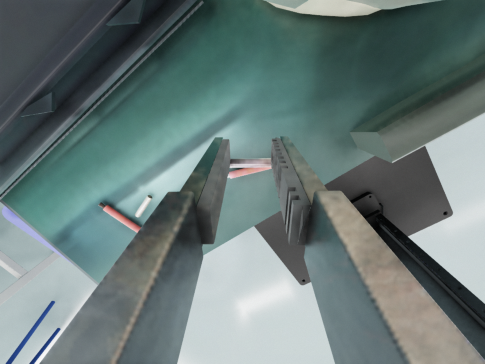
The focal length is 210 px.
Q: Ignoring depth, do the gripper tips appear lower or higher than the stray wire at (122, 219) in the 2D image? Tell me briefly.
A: In the 2D image, the gripper tips appear higher than the stray wire at (122, 219).
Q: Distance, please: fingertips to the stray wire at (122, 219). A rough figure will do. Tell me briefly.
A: approx 0.13 m
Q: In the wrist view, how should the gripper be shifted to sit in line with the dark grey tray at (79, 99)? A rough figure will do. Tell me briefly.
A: Move the gripper 0.09 m left and 0.02 m up.
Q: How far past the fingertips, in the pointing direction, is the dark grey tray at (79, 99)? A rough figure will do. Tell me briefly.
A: 0.02 m from the fingertips.
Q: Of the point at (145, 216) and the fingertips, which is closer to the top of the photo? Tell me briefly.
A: The fingertips are closer to the top edge than the point at (145, 216).
